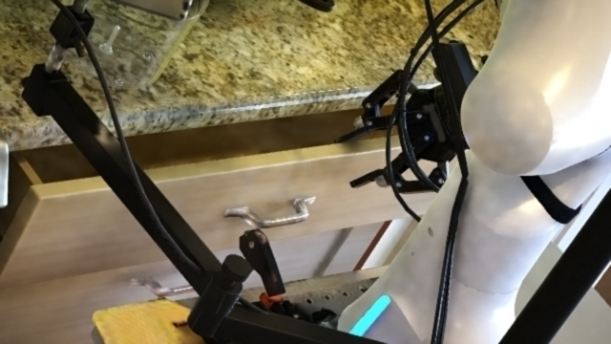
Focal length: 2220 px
Looking through the camera, the point at (x=593, y=324) is about 2.39 m away.
The point at (x=116, y=201) and the point at (x=344, y=308) sit about 0.25 m from each other.
The point at (x=116, y=201) sits 2.17 m from the camera.
The camera is separated from the point at (x=31, y=184) by 2.14 m.
Measured from the camera, the point at (x=161, y=341) is 2.05 m away.
